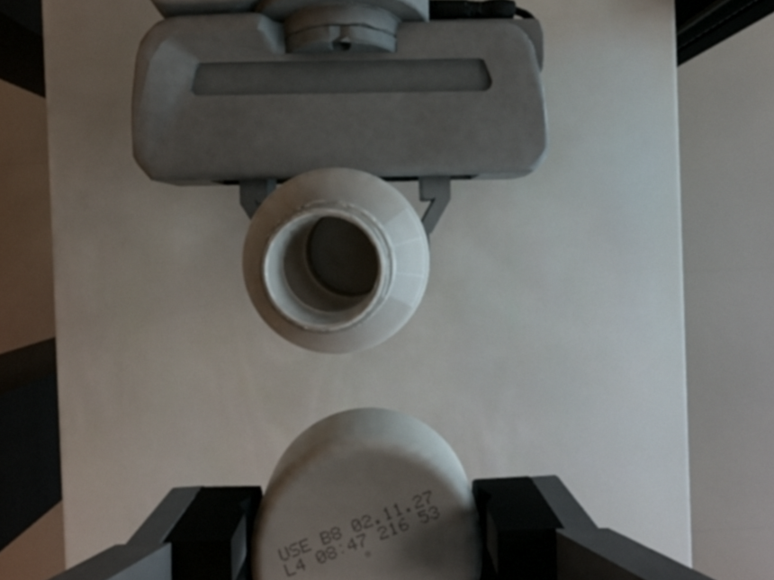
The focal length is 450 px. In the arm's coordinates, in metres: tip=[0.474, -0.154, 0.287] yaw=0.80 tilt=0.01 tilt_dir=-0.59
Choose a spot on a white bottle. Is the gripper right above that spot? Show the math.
White bottle: pixel (353, 280)
Where the gripper would land: (373, 308)
Offset right in the image ≈ -0.012 m
Offset up in the image ≈ 0.023 m
Image right, in the arm's axes = (cos(yaw), sin(yaw)) = (cos(0.80), sin(0.80)) = (0.697, 0.717)
Image up, in the arm's axes = (-sin(yaw), cos(yaw)) = (-0.717, 0.697)
Move = offset right × image right + offset up × image up = -0.012 × (0.697, 0.717) + 0.023 × (-0.717, 0.697) = (-0.025, 0.007) m
Target = tip + move = (0.474, -0.154) + (-0.025, 0.007) = (0.449, -0.147) m
Length of the move = √((-0.025)² + 0.007²) = 0.026 m
Lined up (within 0.02 m)? 0.026 ≥ 0.02, so no
